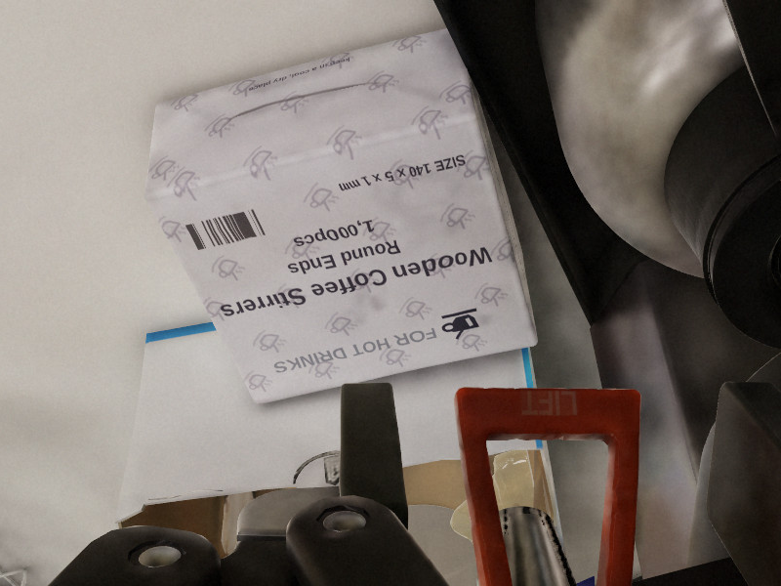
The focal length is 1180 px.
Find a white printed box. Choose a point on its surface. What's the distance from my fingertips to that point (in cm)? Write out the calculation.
Where the fingertips would meet: at (549, 438), depth: about 16.9 cm
White printed box: at (308, 259), depth: about 52.5 cm
Ahead = object depth - fingertip depth = 52.5 - 16.9 = 35.6 cm
Right of the fingertips: about -5.0 cm
Down from the fingertips: about -4.2 cm
Straight-line distance = sqrt(ahead^2 + right^2 + down^2) = sqrt(35.6^2 + (-5.0)^2 + (-4.2)^2) = 36.2 cm
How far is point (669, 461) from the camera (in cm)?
49.0
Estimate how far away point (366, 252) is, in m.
0.522
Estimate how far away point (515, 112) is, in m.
0.536
